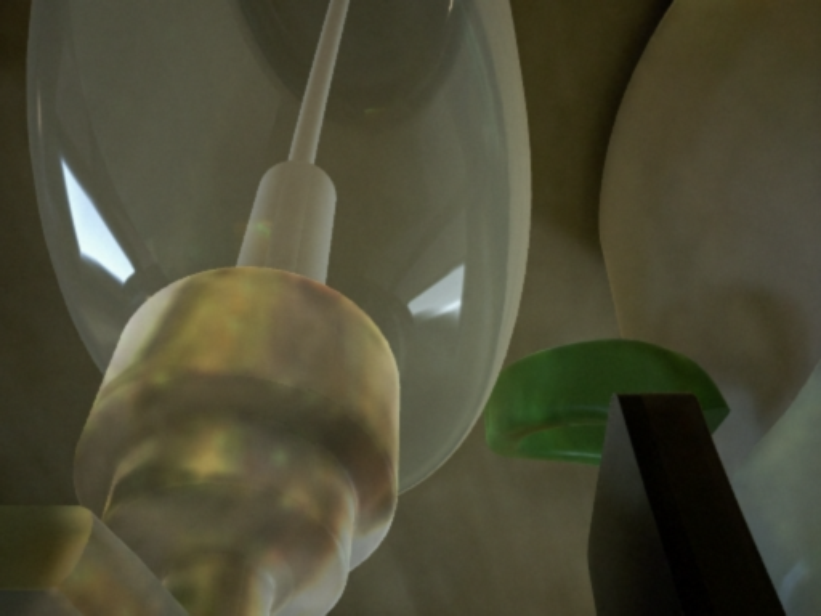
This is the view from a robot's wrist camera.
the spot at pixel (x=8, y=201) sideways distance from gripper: Left by 12.7cm.
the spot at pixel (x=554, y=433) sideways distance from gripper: Right by 5.2cm.
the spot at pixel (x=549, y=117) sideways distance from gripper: Right by 5.8cm.
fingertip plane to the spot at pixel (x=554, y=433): 12.6cm.
